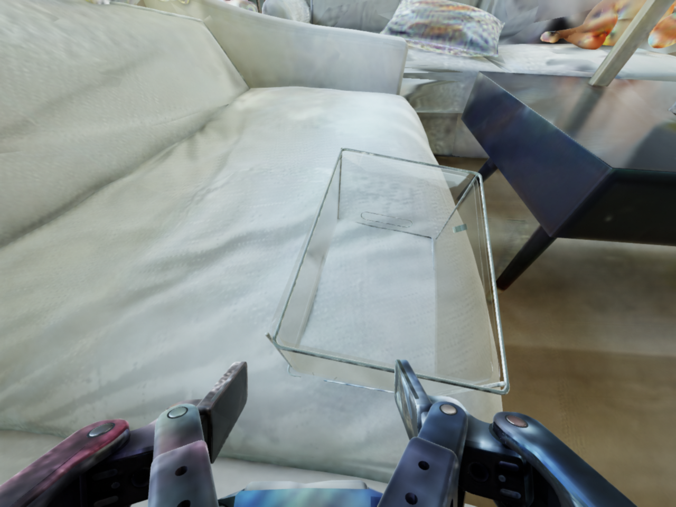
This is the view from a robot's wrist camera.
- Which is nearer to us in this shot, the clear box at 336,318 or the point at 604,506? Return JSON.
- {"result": "point at 604,506"}
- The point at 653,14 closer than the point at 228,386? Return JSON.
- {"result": false}
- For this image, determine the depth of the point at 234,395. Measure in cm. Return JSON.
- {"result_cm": 11.1}
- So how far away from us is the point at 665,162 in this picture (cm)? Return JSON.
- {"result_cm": 38.8}
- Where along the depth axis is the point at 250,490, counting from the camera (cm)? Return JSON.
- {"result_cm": 6.0}
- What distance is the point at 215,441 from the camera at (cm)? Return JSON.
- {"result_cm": 9.3}
